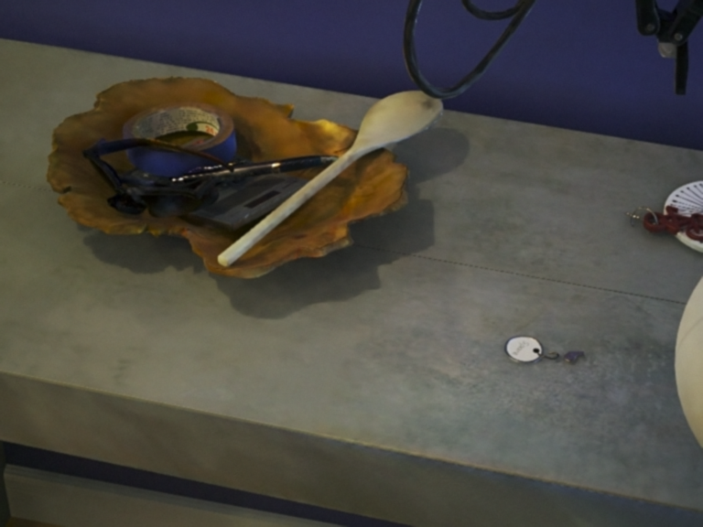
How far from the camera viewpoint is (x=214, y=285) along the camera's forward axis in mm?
1252

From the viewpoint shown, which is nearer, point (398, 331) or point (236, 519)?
point (398, 331)

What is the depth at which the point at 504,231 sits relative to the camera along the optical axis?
4.318 feet

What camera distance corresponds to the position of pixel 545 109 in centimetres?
144.9

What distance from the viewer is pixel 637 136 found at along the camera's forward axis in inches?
56.94

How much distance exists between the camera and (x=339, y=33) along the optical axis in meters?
1.443

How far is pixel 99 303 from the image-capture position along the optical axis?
1232 mm

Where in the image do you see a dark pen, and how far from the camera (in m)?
(293, 165), 1.288 m

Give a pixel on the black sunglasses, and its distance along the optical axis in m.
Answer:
[127, 198], 1.253 m

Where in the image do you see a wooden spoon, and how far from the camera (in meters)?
(385,122), 1.350 meters

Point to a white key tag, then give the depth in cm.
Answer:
[527, 351], 119.9 cm

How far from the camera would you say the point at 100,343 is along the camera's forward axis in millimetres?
1196

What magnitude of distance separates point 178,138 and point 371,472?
400 millimetres

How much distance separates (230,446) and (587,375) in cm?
28.3

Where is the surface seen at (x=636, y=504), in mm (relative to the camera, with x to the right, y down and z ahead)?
(206, 174, 1093)

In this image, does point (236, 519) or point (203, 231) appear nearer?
point (203, 231)

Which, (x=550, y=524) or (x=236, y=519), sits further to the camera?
(x=236, y=519)

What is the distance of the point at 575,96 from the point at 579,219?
15.6 centimetres

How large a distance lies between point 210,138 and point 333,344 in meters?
0.273

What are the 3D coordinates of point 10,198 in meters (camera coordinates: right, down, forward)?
(-0.301, -0.058, 1.334)

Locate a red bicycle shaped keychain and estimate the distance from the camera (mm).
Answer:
[676,225], 1309 mm

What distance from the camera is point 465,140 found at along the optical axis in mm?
1419

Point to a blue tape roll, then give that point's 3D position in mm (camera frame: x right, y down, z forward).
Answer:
[152, 119], at (-178, -129, 1352)
